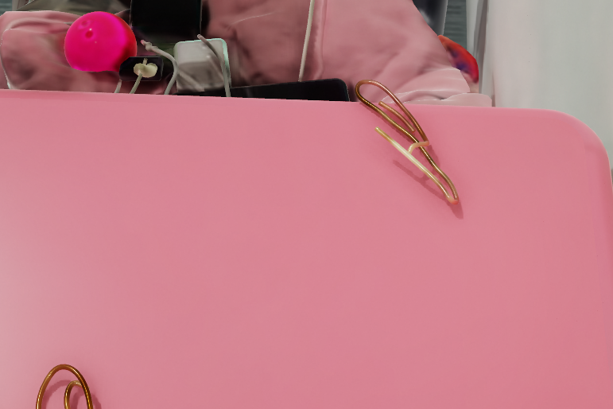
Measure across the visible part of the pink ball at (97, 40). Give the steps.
Real size ≈ 5.4 cm
Endpoints: (64, 40), (136, 42)
Size in pixels = sqrt((136 - 64)^2 + (42 - 40)^2) = 72 px
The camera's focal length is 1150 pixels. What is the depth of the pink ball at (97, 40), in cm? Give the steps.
Depth = focal length * real size / size in pixels = 1150 * 5.4 / 72 = 86.2 cm
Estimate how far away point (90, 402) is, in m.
0.36
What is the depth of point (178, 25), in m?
0.93
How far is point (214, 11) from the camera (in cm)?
94.4
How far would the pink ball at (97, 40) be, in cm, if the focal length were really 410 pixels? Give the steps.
Depth = focal length * real size / size in pixels = 410 * 5.4 / 72 = 30.8 cm
